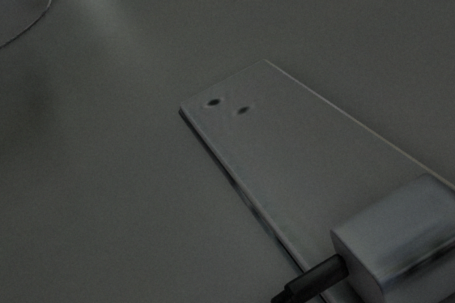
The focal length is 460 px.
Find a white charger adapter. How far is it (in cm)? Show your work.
Position in the image: (400, 267)
Endpoints: (392, 192), (454, 292)
Size in the image = √((454 - 392)² + (292 - 192)²) = 118 px
Physical size ≈ 4.3 cm
Depth = focal length · physical size / size in the image = 460 · 4.3 / 118 = 16.8 cm
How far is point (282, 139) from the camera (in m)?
0.286
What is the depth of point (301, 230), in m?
0.225
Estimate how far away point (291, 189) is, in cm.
24.9
